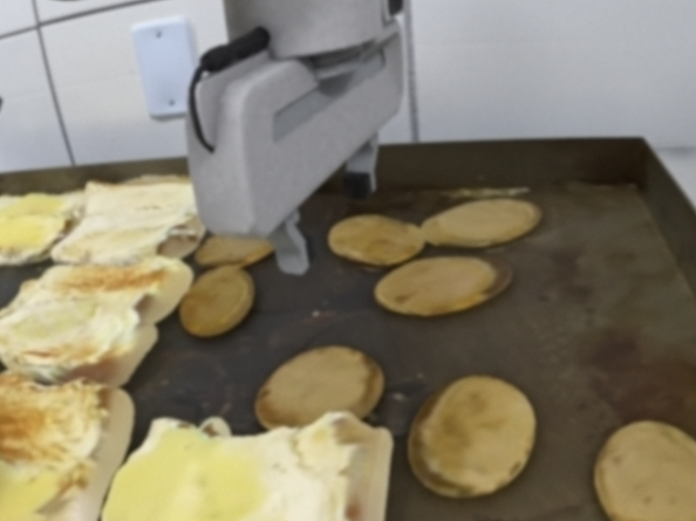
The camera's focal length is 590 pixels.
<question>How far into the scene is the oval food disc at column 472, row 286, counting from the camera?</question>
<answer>0.444 m</answer>
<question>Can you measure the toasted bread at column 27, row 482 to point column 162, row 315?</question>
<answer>0.185 m</answer>
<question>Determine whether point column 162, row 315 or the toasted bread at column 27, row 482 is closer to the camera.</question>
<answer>the toasted bread at column 27, row 482</answer>
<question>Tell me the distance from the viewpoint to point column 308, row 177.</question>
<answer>0.313 m</answer>
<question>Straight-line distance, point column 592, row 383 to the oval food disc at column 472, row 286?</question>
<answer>0.126 m</answer>
